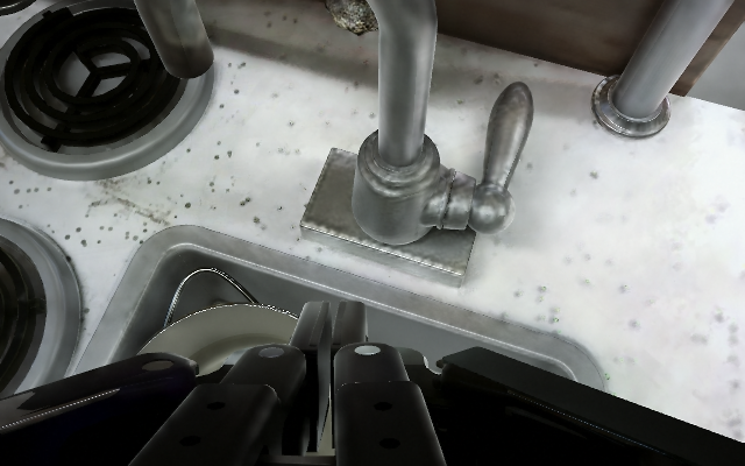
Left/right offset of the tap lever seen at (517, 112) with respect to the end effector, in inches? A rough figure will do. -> Right: 3in.
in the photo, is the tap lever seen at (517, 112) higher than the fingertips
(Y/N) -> Y.
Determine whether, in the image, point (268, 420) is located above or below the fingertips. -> Below.
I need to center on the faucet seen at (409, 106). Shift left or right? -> Right.
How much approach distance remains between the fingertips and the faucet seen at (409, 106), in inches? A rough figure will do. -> 3in.
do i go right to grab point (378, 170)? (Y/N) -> Y.
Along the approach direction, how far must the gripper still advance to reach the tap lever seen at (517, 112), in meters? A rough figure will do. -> 0.15m.
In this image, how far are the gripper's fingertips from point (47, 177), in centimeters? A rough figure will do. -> 27cm.
